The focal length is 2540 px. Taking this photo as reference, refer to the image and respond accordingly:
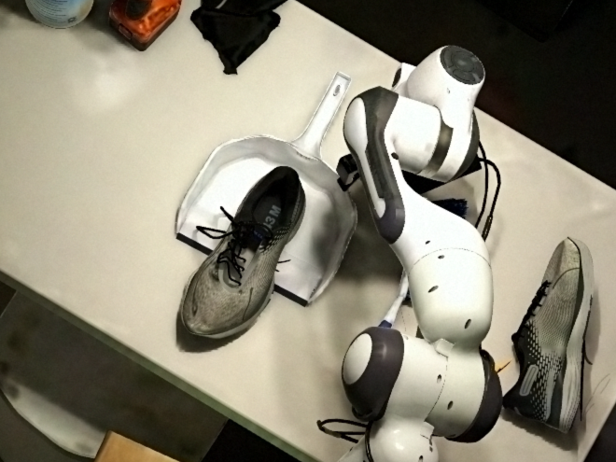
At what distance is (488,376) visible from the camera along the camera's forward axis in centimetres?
326.0

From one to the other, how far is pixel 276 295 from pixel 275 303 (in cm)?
1.3

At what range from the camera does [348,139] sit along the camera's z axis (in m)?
3.453

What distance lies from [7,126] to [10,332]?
35.6 cm

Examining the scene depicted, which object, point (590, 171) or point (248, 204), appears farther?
point (590, 171)

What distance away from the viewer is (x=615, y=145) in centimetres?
484.5

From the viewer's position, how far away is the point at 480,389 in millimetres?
3251

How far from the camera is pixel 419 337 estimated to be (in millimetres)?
3284

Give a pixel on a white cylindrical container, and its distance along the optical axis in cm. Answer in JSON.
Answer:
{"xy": [53, 10], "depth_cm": 377.1}

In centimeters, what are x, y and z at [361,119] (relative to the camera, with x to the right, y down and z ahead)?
(7.2, -15.0, 342.7)

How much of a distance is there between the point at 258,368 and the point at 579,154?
4.226ft

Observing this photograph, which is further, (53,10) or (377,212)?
(53,10)

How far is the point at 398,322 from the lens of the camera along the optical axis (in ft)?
12.424

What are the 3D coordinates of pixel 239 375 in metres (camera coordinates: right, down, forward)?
(-0.101, 0.212, 3.731)

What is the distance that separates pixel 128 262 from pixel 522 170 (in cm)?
62.2

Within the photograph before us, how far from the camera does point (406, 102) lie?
3.450m

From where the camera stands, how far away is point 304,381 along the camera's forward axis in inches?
147.33
